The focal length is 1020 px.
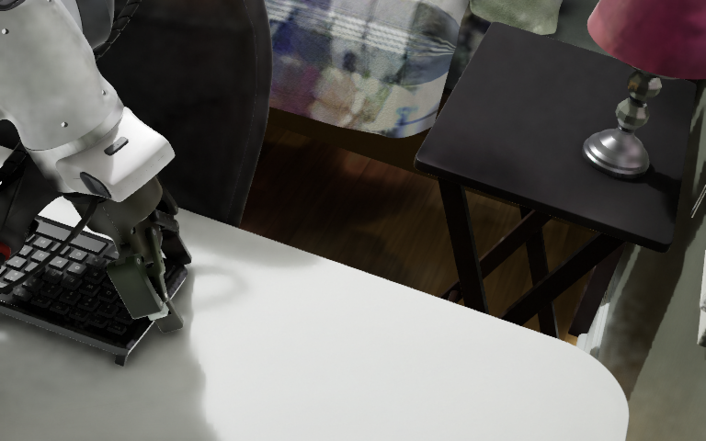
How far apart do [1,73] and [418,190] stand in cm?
174.4

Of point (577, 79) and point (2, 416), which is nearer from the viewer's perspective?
point (2, 416)

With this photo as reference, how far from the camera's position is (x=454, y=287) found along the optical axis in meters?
1.975

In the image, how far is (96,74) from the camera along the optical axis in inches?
32.31

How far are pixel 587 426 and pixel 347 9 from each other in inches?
42.71

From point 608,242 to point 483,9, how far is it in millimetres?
613

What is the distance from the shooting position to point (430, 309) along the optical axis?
102.6 centimetres

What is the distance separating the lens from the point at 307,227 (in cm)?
228.2

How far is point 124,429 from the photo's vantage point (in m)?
0.848

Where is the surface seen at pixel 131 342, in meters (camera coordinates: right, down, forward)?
(-0.196, 0.108, 0.899)

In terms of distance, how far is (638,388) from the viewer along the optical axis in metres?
1.337

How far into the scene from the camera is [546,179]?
4.528 feet

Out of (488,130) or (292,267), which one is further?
(488,130)

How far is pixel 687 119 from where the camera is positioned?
1574mm

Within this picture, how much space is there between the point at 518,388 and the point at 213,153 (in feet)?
1.308

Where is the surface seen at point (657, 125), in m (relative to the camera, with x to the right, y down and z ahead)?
(0.464, -0.145, 1.546)

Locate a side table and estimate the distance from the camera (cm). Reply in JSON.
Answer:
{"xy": [555, 90], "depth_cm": 157.8}

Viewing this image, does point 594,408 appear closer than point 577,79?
Yes
